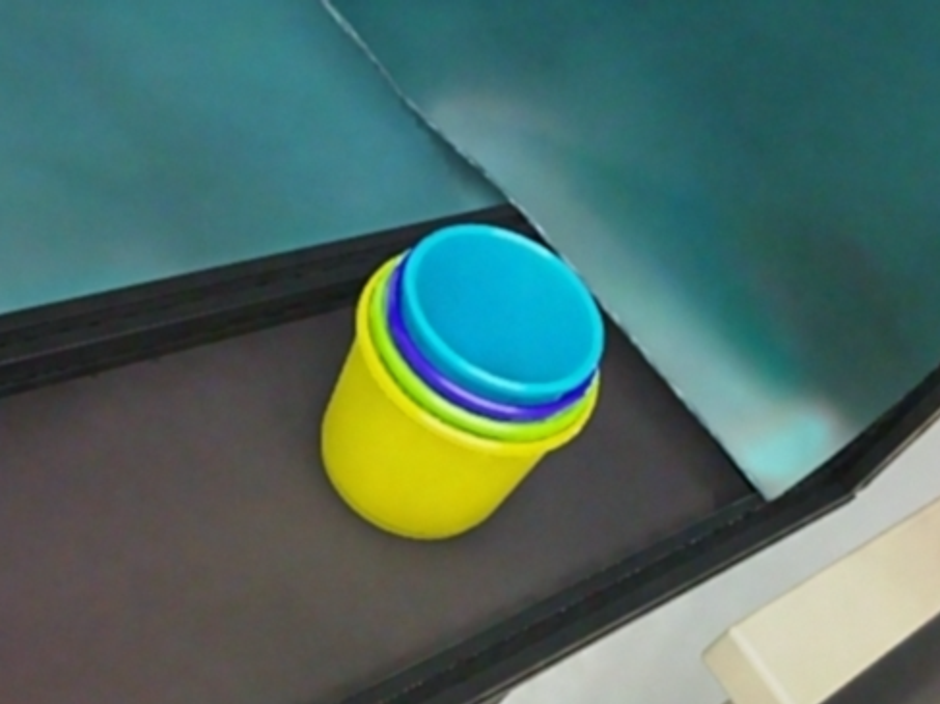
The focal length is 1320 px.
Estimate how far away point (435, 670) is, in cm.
41.3
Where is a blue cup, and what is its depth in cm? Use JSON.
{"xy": [502, 340], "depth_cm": 47.1}
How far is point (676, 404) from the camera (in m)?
0.567
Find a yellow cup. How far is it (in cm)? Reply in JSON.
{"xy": [390, 446], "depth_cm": 42.7}
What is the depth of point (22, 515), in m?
0.405
